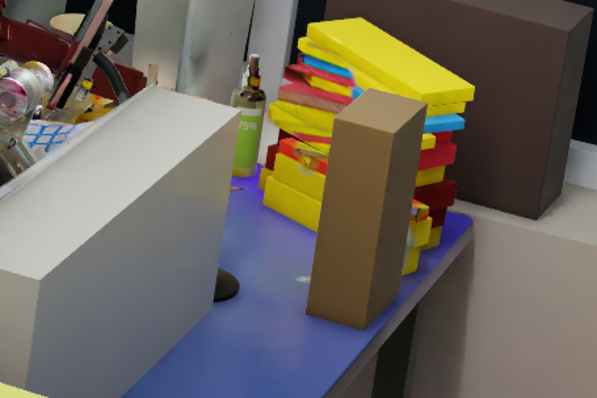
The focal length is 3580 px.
[request] Report the depth value at the carton at x=377, y=247. Give it in m.
[reply] about 3.97 metres
[request] Can u tell how long the carton at x=377, y=247 is
Give it in m.
[reply] about 0.27 metres
